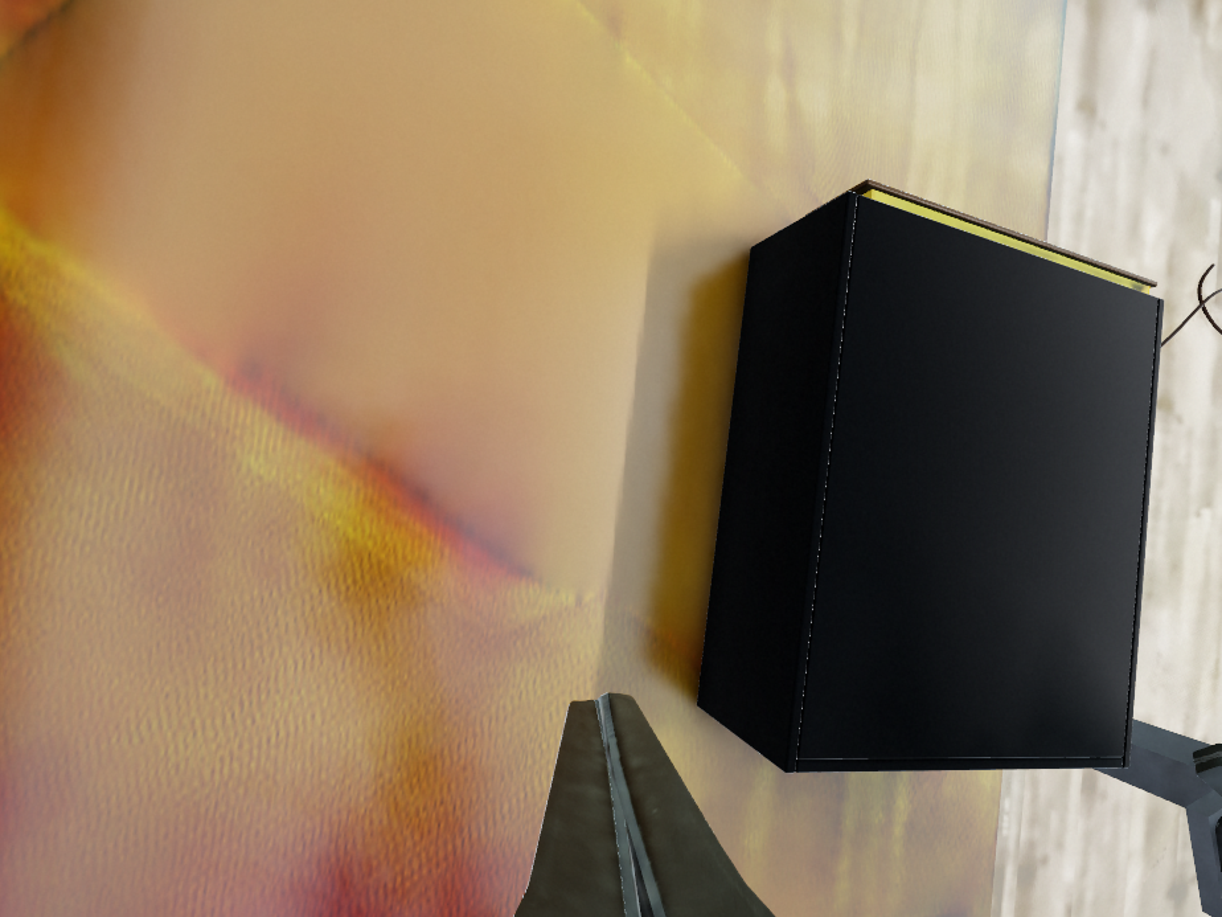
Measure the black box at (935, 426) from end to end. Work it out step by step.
Physical size ≈ 25.5 cm
Edges: (910, 771), (952, 209)
Apparent size = √((952 − 910)² + (771 − 209)²) = 564 px
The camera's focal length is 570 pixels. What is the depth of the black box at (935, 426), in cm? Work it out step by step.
Distance = focal length × physical size / apparent size = 570 × 25.5 / 564 = 25.8 cm
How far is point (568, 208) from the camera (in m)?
0.277
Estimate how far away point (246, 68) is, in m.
0.237
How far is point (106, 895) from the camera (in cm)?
21.9
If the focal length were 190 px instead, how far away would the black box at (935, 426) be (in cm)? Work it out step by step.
Distance = focal length × physical size / apparent size = 190 × 25.5 / 564 = 8.6 cm
